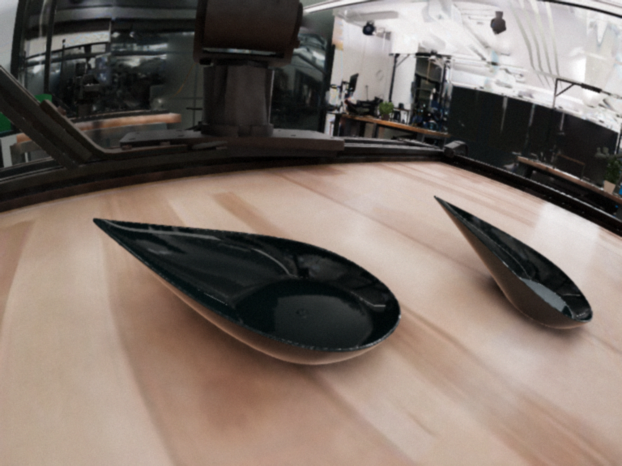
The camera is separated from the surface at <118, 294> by 8.2 centimetres.
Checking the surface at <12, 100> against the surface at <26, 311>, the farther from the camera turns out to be the surface at <12, 100>.
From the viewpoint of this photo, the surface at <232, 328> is 6.2 centimetres away.
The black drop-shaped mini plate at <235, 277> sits 9.3 centimetres from the camera.
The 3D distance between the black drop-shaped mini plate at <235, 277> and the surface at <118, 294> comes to 4.2 centimetres.
